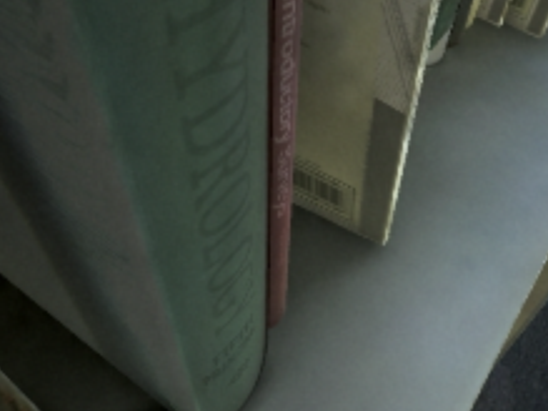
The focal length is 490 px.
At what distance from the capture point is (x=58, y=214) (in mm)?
105

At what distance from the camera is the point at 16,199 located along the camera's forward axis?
118 mm

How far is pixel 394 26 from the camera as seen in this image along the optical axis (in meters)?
0.131

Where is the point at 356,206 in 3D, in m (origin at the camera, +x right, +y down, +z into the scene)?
(0.038, 0.001, 0.218)

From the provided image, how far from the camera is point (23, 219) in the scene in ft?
0.415

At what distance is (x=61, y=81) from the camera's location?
66mm

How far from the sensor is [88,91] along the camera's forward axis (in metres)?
0.063

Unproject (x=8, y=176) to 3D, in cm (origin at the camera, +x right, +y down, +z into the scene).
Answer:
(-5.6, -0.6, 11.0)

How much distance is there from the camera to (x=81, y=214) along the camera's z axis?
0.095 meters

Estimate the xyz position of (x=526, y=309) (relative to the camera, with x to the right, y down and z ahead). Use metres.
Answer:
(0.665, 0.272, 1.221)

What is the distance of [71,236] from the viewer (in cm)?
11.0

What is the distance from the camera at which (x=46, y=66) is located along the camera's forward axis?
0.066 meters
